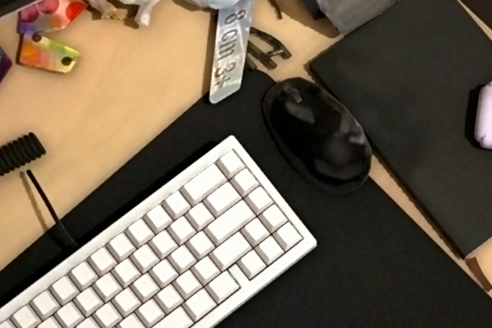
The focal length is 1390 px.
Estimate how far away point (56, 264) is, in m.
1.16
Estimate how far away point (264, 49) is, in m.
1.23
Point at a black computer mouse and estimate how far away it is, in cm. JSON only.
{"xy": [334, 156], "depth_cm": 116.7}
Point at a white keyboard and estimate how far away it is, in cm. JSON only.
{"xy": [230, 228], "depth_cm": 114.1}
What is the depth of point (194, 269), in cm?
113.4
